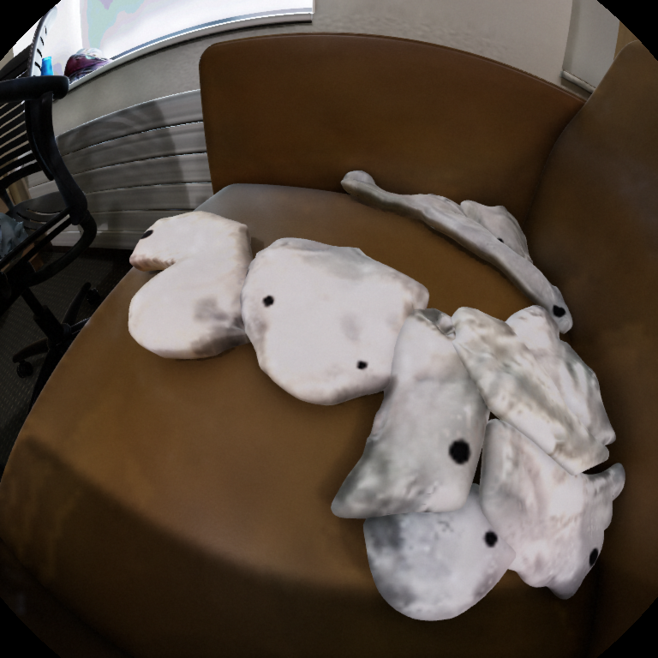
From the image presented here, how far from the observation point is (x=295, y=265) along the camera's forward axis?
0.184m

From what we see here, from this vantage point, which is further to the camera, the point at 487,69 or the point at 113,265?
the point at 113,265

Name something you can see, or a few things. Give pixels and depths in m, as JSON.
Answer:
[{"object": "black chair", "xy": [73, 199], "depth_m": 0.307}]

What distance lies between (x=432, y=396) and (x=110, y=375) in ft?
0.722

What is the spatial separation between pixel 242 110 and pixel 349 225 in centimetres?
24.6

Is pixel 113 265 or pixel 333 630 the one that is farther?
pixel 113 265

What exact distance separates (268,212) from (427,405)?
0.294m

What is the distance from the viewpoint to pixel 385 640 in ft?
0.284

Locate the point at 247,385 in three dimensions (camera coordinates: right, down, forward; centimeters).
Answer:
(-5.0, 3.5, 17.3)

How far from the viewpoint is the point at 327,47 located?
24.5cm

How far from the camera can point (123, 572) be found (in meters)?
0.097

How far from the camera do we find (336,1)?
12.48 inches

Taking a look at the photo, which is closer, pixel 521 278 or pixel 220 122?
pixel 521 278

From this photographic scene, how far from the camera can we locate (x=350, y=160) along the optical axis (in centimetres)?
35.8

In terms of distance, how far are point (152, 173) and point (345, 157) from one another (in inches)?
20.94

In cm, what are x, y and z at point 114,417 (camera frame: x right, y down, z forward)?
(-14.6, 6.0, 15.5)

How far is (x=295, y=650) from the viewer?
0.268ft

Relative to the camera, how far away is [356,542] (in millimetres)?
124
